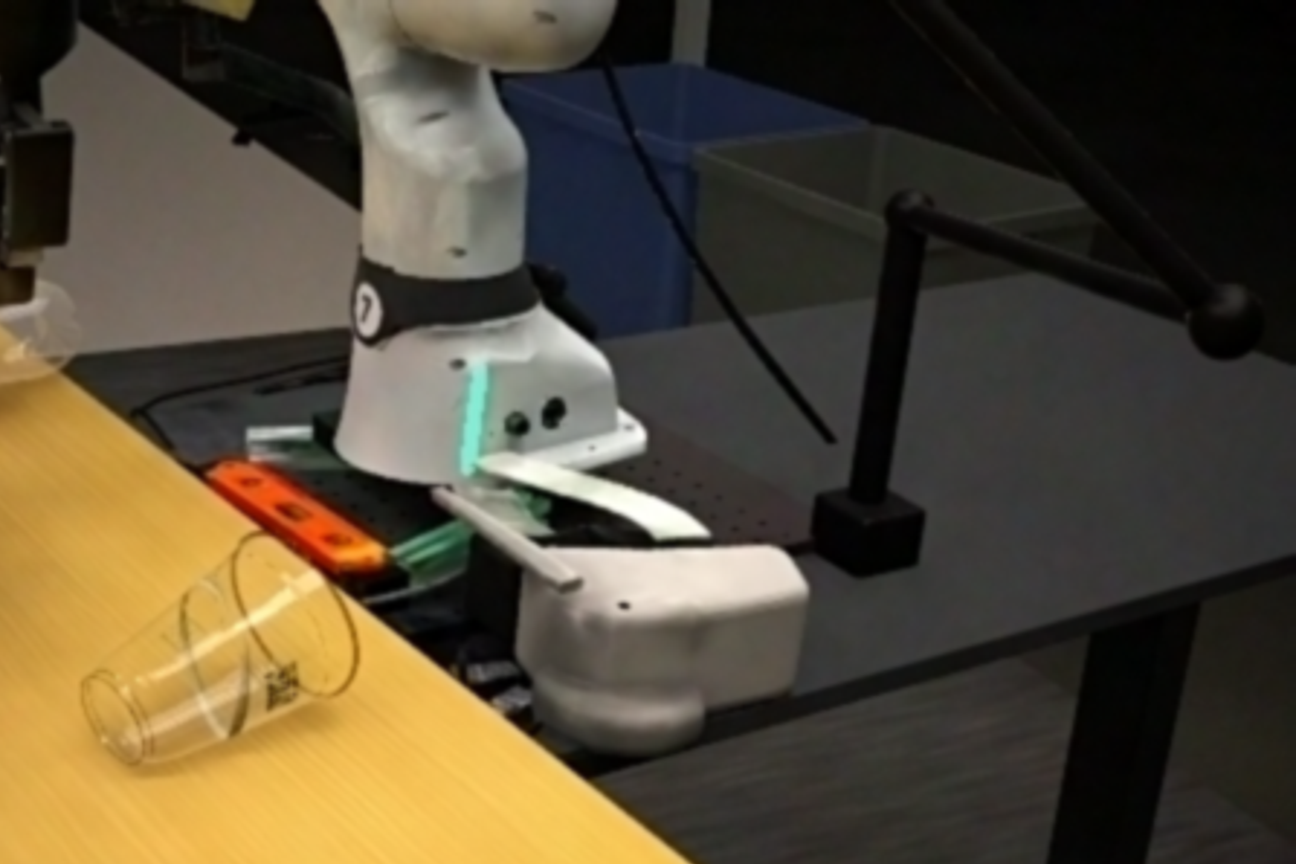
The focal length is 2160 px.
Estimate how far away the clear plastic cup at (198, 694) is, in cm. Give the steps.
Physical span ~ 12.5 cm
Edges: (122, 760), (330, 582)
Apparent span = sqrt((330 - 122)**2 + (760 - 582)**2) = 274 px
Distance from the camera = focal length * physical span / apparent span = 2160 * 12.5 / 274 = 98.5 cm
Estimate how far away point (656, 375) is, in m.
1.90
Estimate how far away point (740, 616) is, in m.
1.30
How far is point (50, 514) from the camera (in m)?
1.24
